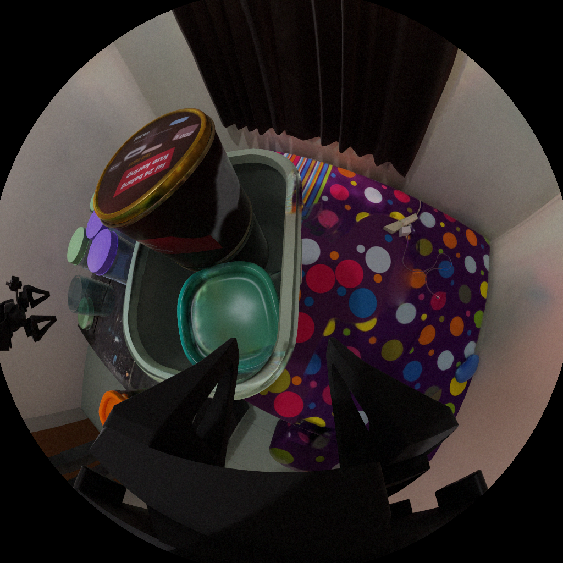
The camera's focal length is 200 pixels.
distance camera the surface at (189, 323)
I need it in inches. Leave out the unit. 8.9
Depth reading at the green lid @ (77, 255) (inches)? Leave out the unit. 11.5
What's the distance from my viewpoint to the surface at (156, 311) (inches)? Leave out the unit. 9.9
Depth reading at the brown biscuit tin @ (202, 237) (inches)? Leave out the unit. 6.8
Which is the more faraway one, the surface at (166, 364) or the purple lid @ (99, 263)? purple lid @ (99, 263)
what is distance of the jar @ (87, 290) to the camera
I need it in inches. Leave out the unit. 11.9
